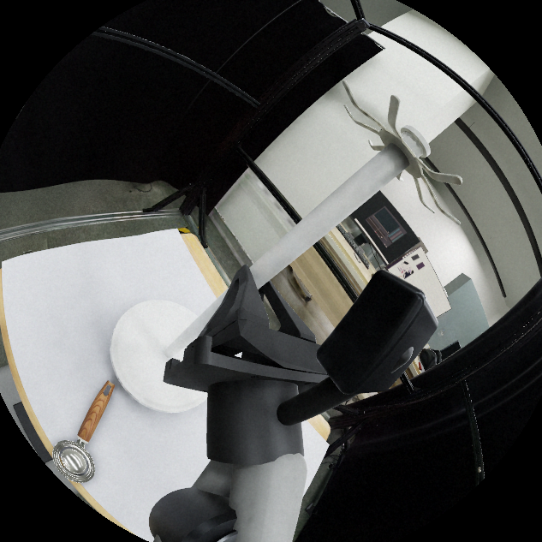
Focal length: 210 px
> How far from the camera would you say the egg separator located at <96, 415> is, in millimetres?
175
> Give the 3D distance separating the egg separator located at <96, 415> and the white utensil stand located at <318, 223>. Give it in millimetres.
395
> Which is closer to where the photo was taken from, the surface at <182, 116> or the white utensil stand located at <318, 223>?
white utensil stand located at <318, 223>
